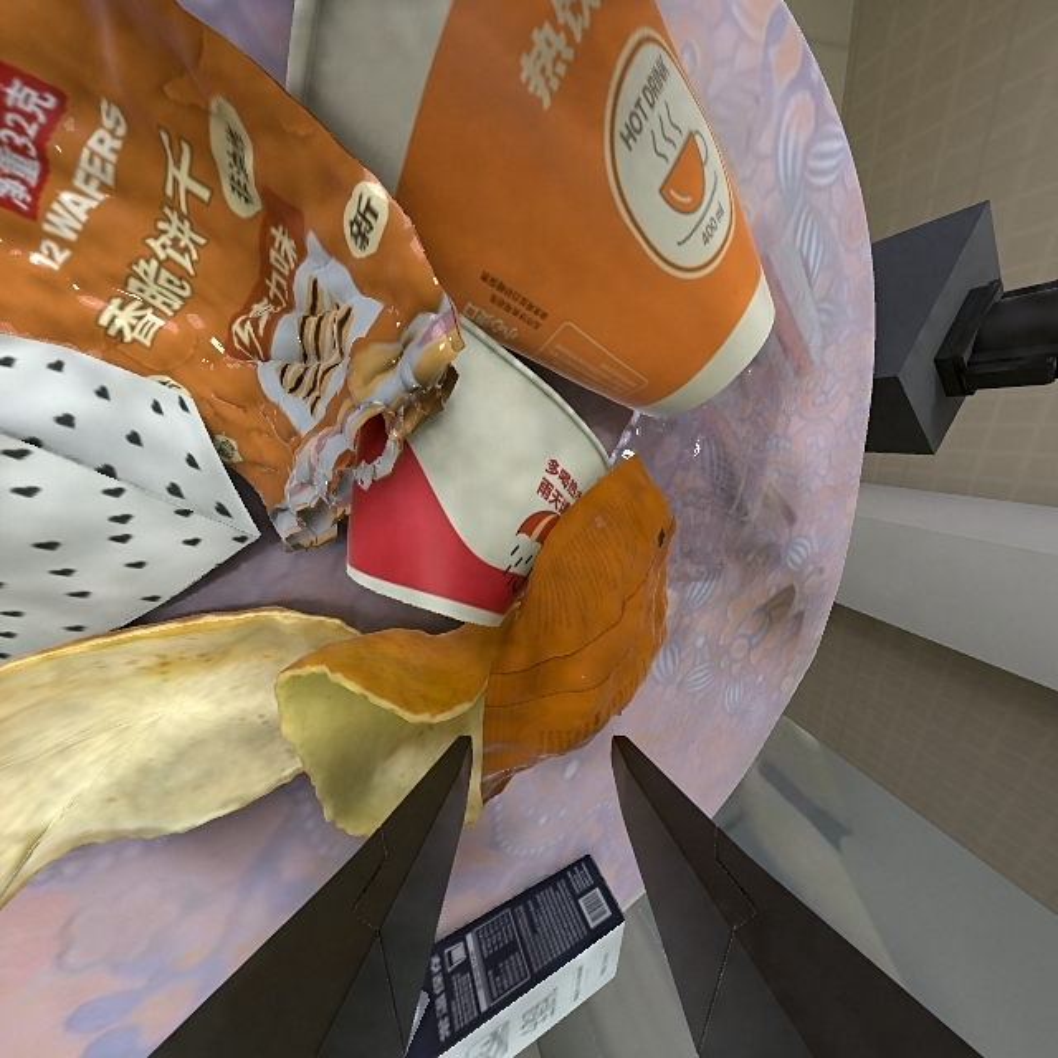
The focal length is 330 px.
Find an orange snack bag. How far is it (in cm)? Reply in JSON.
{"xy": [569, 620], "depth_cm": 10.0}
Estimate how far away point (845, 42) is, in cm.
96.1
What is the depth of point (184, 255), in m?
0.08
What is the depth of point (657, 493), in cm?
13.5
